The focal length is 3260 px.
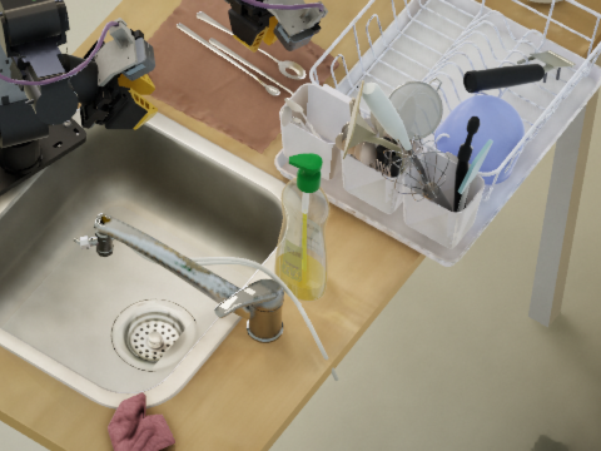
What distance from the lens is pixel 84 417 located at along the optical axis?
430.1cm

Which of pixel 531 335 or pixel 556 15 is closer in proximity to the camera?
pixel 556 15

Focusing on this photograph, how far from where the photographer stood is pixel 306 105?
452.8 cm

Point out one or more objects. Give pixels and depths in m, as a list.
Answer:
- white wire dish rack [569,85]: 4.518 m
- clear soap bottle [302,207]: 4.263 m
- chrome faucet spout [107,232]: 4.303 m
- beige turner [359,125]: 4.321 m
- long spoon [282,70]: 4.660 m

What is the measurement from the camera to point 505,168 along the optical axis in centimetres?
449.2

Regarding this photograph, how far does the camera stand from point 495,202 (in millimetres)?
4534

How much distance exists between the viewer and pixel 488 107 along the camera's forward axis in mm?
4478

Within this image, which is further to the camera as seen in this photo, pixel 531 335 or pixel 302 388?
pixel 531 335

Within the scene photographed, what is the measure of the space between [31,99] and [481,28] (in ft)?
2.817

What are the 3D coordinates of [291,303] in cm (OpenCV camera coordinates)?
(-1.3, 10.6, 442.2)

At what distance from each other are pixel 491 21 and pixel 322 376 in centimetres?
66.1

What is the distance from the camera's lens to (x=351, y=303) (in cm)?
442.6

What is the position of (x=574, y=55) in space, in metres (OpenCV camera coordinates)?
(0.392, -0.243, 4.669)

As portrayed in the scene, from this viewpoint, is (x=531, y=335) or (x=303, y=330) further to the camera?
(x=531, y=335)

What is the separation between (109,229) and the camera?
430.1 cm

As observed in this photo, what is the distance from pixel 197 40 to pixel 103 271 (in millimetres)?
360

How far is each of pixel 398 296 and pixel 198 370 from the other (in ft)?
4.023

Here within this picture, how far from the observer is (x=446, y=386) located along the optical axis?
5433 mm
